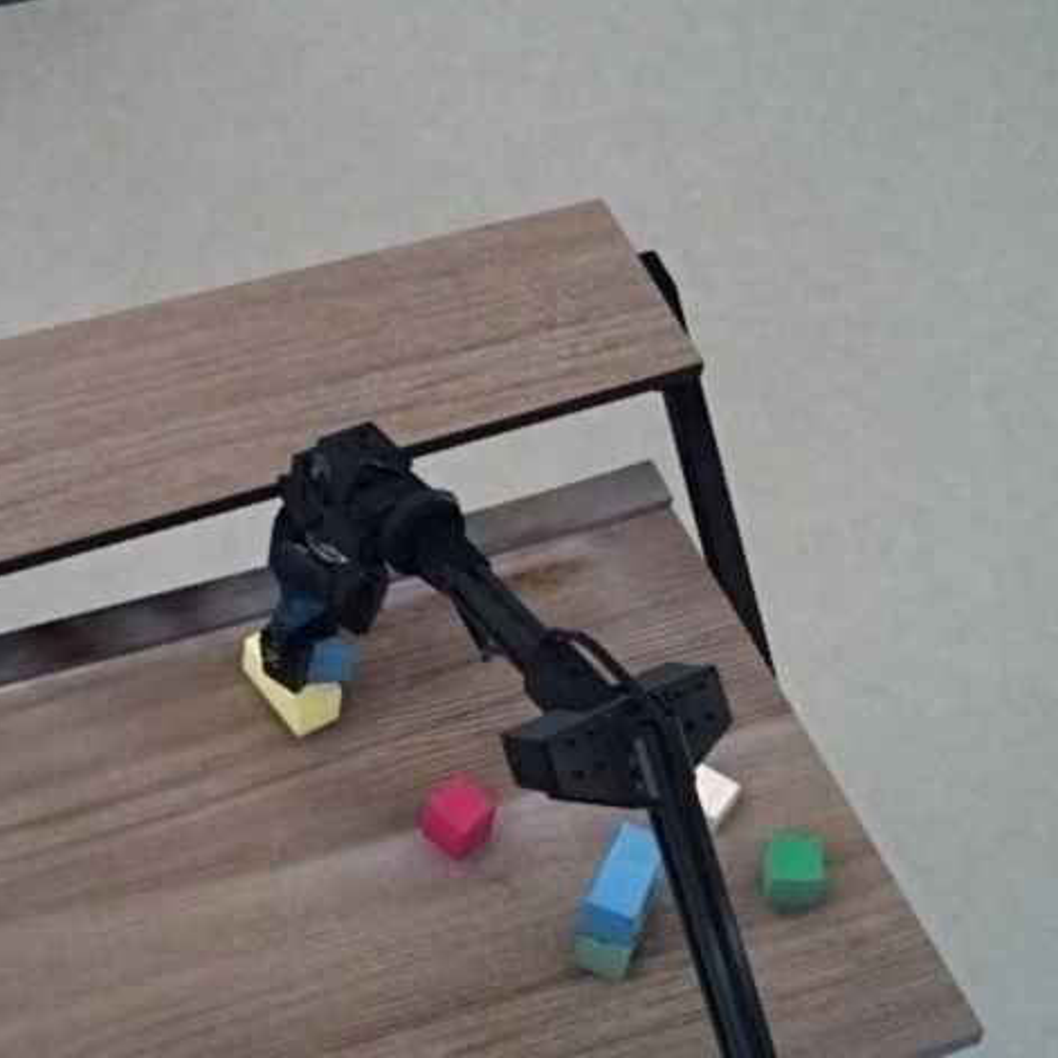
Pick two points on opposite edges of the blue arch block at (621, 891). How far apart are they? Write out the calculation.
Physical size: about 6.7 cm
Edge pixels: (600, 938), (649, 831)
Size in pixels = sqrt((649 - 600)^2 + (938 - 831)^2) = 118 px
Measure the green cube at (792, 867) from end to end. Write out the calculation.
Physical size: about 4.0 cm
Edge pixels: (790, 907), (794, 838)
Size in pixels = sqrt((794 - 790)^2 + (907 - 838)^2) = 69 px
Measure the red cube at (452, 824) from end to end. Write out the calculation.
Physical size: about 4.1 cm
Edge pixels: (433, 844), (482, 795)
Size in pixels = sqrt((482 - 433)^2 + (844 - 795)^2) = 69 px
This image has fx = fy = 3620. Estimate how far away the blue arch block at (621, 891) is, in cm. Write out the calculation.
Depth = focal length * physical size / size in pixels = 3620 * 6.7 / 118 = 205.5 cm
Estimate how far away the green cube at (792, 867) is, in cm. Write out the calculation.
Depth = focal length * physical size / size in pixels = 3620 * 4.0 / 69 = 209.9 cm
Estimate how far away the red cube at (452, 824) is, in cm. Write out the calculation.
Depth = focal length * physical size / size in pixels = 3620 * 4.1 / 69 = 215.1 cm
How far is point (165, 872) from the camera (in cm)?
205.1
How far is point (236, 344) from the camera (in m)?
2.139
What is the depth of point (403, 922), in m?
2.044
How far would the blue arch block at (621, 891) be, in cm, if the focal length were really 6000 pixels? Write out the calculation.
Depth = focal length * physical size / size in pixels = 6000 * 6.7 / 118 = 340.7 cm
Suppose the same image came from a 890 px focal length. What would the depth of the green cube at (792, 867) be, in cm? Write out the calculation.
Depth = focal length * physical size / size in pixels = 890 * 4.0 / 69 = 51.6 cm
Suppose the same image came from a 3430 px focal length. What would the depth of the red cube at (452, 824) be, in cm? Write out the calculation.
Depth = focal length * physical size / size in pixels = 3430 * 4.1 / 69 = 203.8 cm
